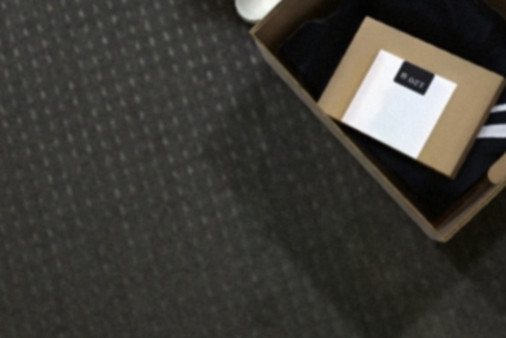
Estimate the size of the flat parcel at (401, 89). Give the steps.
Physical size ≈ 23.7 cm
Edges: (342, 59), (480, 130)
Apparent size = √((480 − 342)² + (130 − 59)²) = 155 px
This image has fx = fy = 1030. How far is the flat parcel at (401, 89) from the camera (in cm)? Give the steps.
Distance from the camera = focal length × physical size ÷ apparent size = 1030 × 23.7 ÷ 155 = 157.5 cm
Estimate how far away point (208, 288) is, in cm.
167.7
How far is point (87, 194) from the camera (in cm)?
172.5
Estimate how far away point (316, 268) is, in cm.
165.6
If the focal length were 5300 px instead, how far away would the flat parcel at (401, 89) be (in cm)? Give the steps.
Distance from the camera = focal length × physical size ÷ apparent size = 5300 × 23.7 ÷ 155 = 810.4 cm
